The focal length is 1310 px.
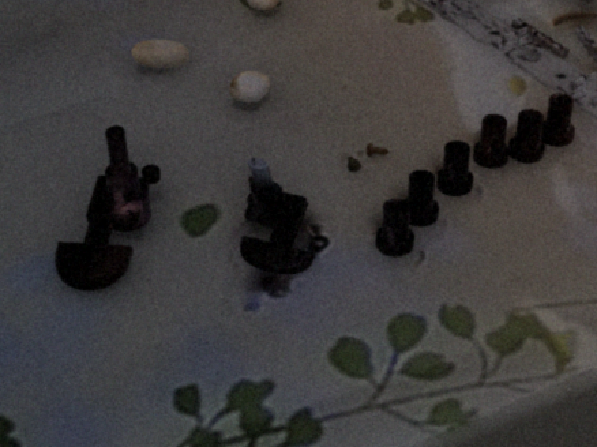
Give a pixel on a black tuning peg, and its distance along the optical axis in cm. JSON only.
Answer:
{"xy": [104, 269], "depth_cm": 36.6}

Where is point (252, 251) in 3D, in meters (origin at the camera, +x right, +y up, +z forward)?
(-0.013, -0.008, 0.376)

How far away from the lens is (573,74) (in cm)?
44.3

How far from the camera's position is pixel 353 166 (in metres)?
0.405

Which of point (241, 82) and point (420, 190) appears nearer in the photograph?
point (420, 190)

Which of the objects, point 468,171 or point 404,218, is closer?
point 404,218

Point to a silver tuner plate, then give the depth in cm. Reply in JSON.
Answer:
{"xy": [577, 87], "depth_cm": 43.2}

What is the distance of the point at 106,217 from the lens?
37.7cm

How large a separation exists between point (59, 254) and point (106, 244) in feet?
0.044

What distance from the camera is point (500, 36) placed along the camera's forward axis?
46.1cm

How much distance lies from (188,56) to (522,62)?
11.5 centimetres

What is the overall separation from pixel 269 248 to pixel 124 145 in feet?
0.165

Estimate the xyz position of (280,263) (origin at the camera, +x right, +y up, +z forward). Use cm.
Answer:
(-0.5, -1.1, 37.2)

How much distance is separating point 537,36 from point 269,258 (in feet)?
0.477

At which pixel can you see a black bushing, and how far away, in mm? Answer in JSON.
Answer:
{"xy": [532, 143], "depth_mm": 406}

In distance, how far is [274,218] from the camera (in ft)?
1.241

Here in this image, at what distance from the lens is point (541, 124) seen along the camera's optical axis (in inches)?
15.86

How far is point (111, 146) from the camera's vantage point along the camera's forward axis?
368 mm

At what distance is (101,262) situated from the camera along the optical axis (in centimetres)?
36.7

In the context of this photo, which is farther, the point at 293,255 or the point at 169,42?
the point at 169,42
